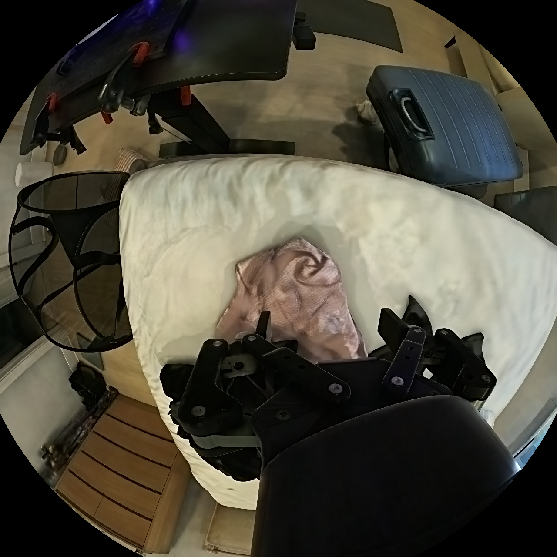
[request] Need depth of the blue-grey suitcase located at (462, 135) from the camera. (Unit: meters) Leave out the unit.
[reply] 0.404
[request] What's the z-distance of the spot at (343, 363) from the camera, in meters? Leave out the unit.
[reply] 0.093
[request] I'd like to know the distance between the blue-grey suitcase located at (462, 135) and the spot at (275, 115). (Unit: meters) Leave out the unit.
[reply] 0.766
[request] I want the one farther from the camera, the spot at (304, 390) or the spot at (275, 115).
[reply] spot at (275, 115)
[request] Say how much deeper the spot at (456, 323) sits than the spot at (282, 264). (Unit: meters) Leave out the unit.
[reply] 0.065
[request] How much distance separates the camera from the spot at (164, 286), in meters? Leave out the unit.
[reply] 0.320
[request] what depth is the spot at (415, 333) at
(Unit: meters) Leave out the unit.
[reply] 0.106
